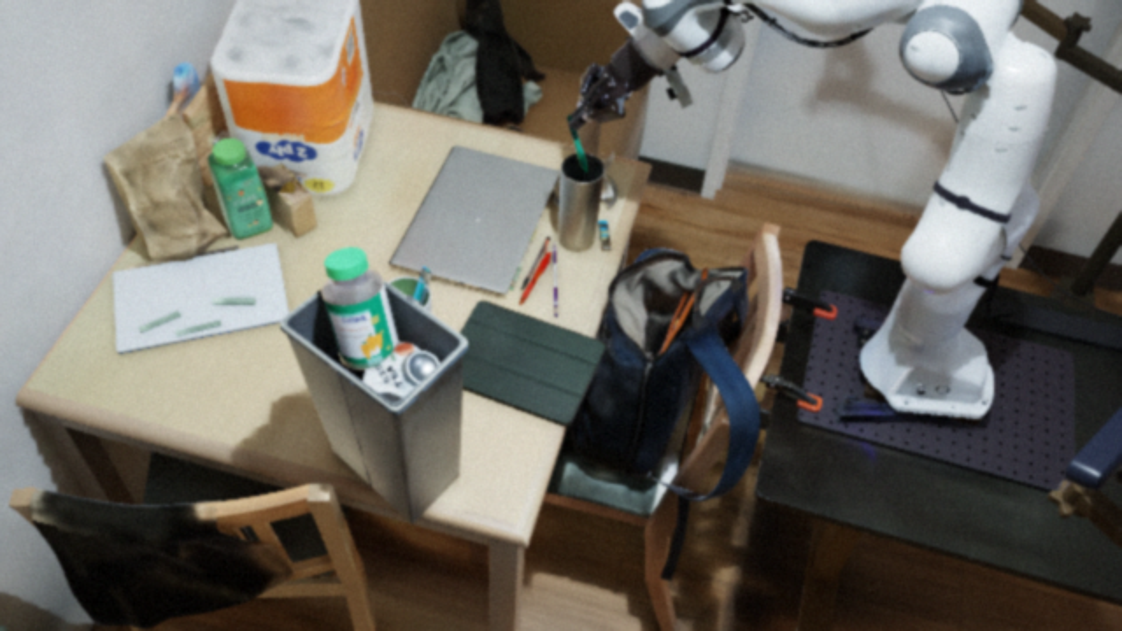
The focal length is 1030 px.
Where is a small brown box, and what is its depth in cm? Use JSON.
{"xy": [298, 209], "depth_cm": 193.5}
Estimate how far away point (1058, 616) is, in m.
2.402
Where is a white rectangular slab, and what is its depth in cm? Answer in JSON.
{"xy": [251, 291], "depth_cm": 188.5}
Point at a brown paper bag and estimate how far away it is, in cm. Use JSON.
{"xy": [135, 167], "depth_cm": 179.9}
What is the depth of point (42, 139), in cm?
164.0
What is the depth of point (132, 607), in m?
1.682
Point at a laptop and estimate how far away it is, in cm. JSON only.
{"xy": [484, 223], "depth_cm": 200.5}
